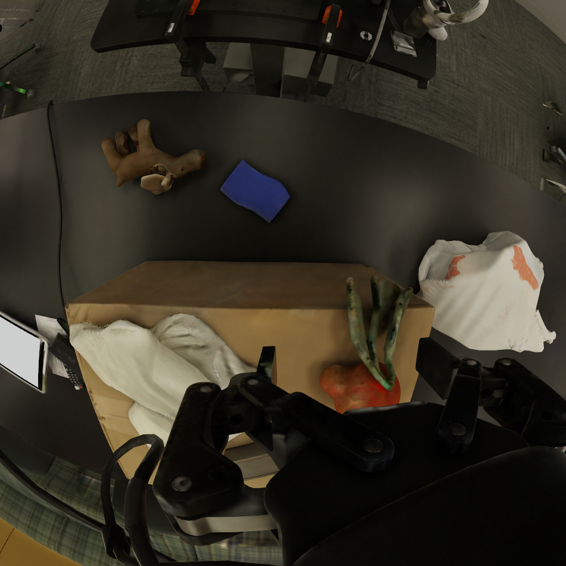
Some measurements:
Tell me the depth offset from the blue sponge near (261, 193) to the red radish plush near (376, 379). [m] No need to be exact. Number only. -0.23
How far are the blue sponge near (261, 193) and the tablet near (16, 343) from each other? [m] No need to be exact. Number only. 0.77
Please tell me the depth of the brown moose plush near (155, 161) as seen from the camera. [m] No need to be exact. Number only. 0.43
